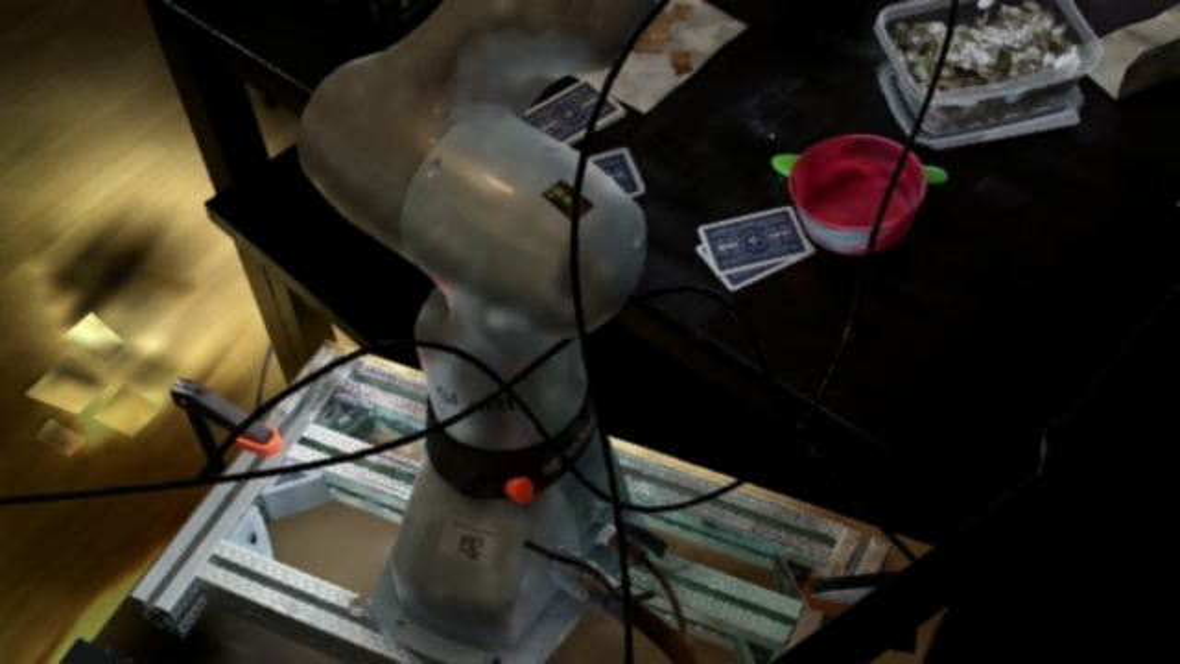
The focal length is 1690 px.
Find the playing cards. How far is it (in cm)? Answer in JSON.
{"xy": [775, 244], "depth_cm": 150.0}
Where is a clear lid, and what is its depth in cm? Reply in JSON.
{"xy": [932, 141], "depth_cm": 156.0}
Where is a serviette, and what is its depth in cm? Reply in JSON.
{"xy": [705, 26], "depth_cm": 170.7}
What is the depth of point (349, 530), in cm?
136.1
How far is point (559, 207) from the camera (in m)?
0.960
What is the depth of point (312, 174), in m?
1.068
